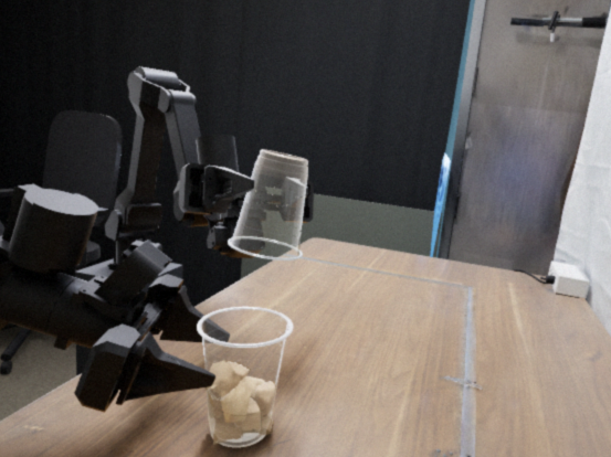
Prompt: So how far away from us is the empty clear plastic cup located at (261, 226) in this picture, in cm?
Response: about 56.8 cm

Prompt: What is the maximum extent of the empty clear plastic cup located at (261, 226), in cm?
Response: about 12.7 cm

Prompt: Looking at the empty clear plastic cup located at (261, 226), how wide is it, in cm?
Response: about 7.4 cm

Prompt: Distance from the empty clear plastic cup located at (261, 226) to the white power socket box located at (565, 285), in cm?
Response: about 81.0 cm

